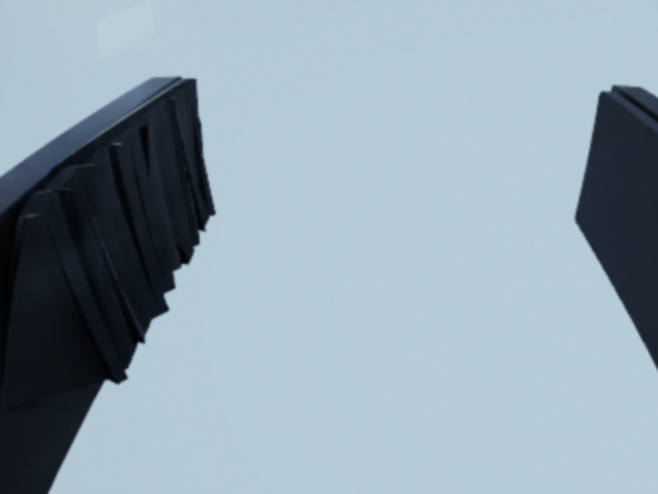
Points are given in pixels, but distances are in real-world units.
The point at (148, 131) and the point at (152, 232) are 1.5 centimetres apart.
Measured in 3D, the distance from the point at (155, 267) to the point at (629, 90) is 8.3 centimetres.
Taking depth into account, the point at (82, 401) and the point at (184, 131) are 4.6 centimetres apart.
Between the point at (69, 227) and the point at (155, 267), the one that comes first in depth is the point at (69, 227).
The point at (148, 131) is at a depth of 6.2 centimetres.
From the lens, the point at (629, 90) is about 6.6 centimetres away.
